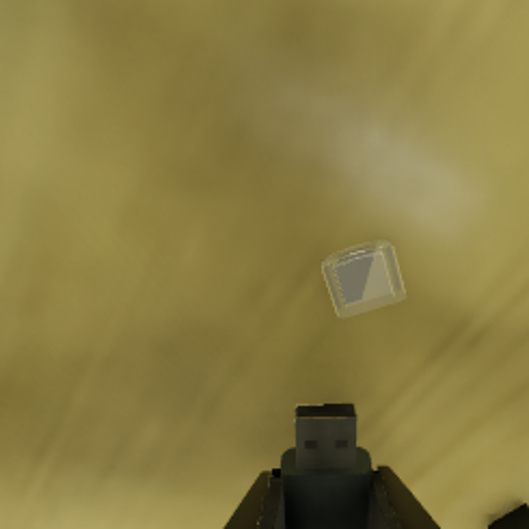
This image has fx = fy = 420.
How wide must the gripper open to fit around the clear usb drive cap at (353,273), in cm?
2

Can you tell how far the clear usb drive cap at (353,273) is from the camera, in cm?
10

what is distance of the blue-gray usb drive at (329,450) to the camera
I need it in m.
0.08

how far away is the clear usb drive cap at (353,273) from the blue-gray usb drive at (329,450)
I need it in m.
0.04

